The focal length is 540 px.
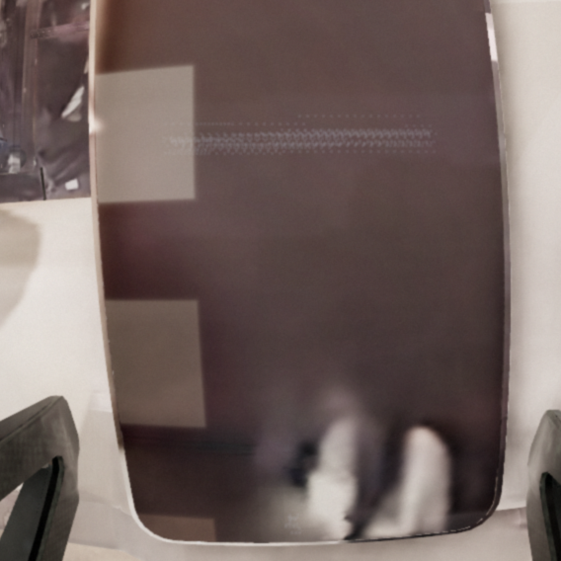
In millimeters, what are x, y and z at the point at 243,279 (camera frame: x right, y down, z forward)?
(-6, 0, 92)

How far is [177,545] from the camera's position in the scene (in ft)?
0.375

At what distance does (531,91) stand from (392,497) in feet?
0.274

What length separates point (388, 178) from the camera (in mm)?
88

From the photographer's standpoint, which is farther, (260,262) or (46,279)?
(46,279)

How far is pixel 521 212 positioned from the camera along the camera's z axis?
0.316ft

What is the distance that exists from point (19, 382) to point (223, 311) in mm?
67

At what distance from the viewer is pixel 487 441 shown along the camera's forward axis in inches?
3.65

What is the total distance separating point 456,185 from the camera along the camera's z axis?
0.087m

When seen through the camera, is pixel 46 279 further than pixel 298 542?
Yes

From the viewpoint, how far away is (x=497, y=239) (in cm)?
8.8

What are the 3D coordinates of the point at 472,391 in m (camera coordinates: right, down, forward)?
(0.035, 0.021, 0.092)

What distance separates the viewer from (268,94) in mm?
87

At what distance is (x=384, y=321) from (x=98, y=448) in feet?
0.257

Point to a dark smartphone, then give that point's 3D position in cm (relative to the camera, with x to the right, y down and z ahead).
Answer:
(225, 118), at (-1.0, -2.8, 8.8)

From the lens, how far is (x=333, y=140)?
3.45 inches

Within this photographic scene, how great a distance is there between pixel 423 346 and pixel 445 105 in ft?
0.138
